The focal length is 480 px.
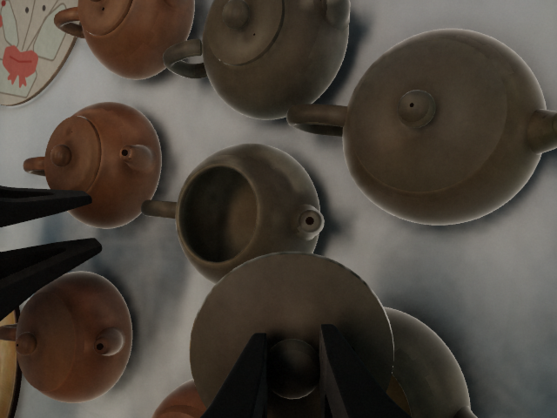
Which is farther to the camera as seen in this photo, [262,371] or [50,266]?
[50,266]

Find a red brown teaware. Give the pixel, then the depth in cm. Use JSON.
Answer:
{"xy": [44, 323], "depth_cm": 28.3}

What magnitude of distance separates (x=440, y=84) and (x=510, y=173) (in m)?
0.041

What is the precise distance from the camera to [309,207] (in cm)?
21.6

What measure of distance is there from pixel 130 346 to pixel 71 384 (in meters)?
0.038

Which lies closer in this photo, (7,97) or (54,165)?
(54,165)

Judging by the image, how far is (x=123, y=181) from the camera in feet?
0.923

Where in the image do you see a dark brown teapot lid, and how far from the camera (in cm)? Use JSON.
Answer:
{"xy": [446, 101], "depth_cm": 17.5}

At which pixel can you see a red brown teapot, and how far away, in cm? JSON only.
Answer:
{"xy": [93, 340], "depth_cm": 27.9}

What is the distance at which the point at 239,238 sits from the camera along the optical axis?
0.272 metres

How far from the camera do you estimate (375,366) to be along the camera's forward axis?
4.66 inches

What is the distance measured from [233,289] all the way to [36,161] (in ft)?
0.817

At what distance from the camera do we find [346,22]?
0.228 metres

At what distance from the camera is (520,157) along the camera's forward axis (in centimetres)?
17.4

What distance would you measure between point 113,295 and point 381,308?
0.729 ft

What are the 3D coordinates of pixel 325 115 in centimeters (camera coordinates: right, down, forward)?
(2.0, -4.1, 21.0)

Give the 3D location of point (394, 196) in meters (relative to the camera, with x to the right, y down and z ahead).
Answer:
(0.046, -0.005, 0.190)

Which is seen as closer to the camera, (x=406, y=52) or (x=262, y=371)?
(x=262, y=371)

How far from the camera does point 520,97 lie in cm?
17.1

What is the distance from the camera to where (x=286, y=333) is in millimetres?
116
